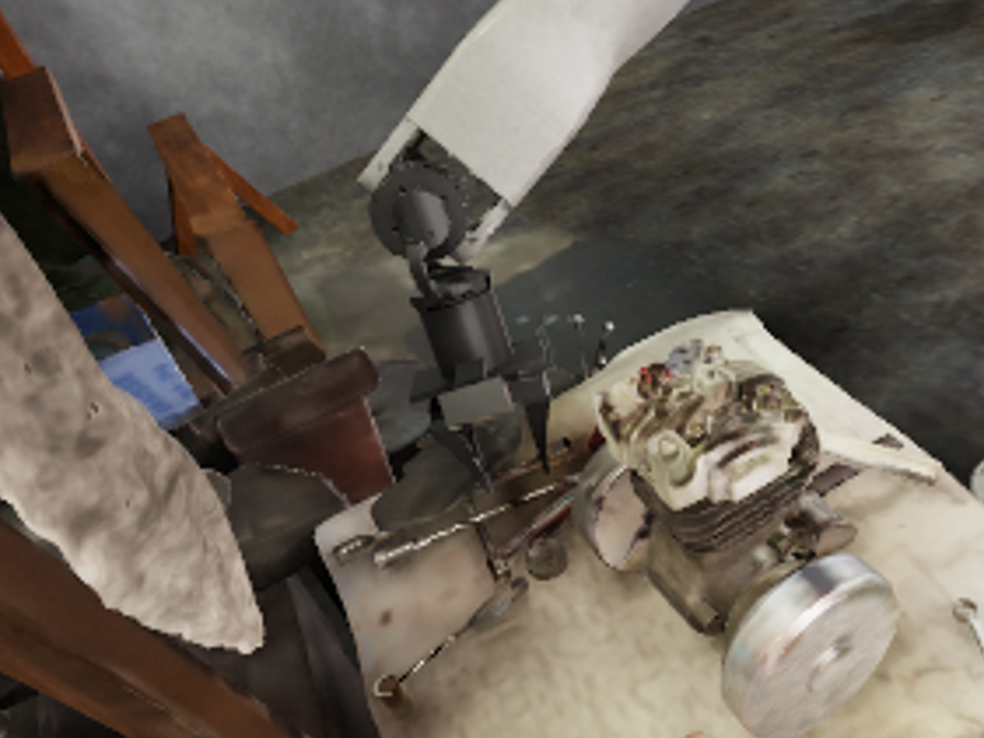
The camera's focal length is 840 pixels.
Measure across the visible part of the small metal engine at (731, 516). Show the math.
True size ≈ 25.0 cm
Endpoints: (619, 385), (868, 675)
Size in the image = √((868 - 619)² + (675 - 385)²) = 382 px
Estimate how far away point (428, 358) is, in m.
1.530
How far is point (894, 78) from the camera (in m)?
2.030
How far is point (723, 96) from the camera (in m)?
2.158
